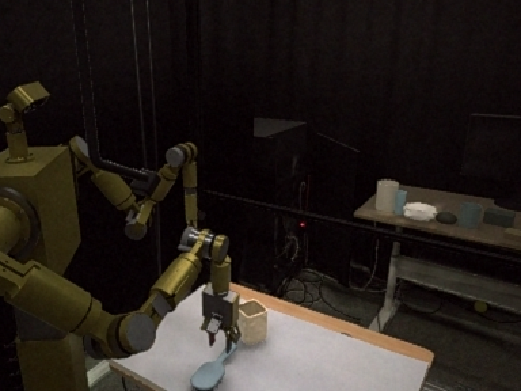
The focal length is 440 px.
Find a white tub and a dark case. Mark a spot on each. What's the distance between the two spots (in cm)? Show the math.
White tub: at (387, 194), depth ≈ 215.5 cm
Dark case: at (489, 217), depth ≈ 201.4 cm
Gap in the image plane ≈ 42.5 cm
Depth gap = 215.5 - 201.4 = 14.1 cm
Straight-line distance = √(gap in the image plane² + depth gap²) = √(42.5² + 14.1²) = 44.8 cm
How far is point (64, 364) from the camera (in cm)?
120.2
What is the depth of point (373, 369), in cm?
123.1
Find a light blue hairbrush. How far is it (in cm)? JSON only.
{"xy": [213, 369], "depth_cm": 118.0}
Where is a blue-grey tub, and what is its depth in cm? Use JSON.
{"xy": [467, 209], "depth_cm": 195.2}
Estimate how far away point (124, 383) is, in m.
2.129
